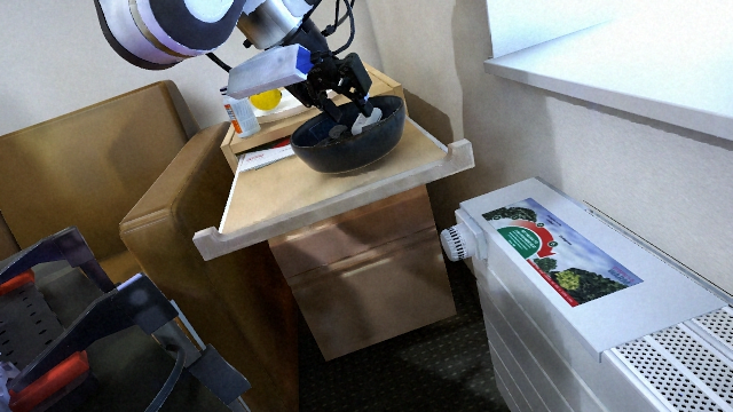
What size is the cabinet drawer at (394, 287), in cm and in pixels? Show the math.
Physical size ≈ 38.0 cm
Edge pixels: (305, 319), (445, 269)
Size in the image = √((445 − 305)² + (319 − 269)²) = 149 px
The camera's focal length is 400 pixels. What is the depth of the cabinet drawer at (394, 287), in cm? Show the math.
Distance from the camera = focal length × physical size / size in the image = 400 × 38.0 / 149 = 102.0 cm
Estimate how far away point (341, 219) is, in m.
0.914
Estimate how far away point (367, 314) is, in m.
1.043
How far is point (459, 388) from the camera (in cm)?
100.6
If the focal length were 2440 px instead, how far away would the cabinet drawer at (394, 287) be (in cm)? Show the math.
Distance from the camera = focal length × physical size / size in the image = 2440 × 38.0 / 149 = 622.3 cm
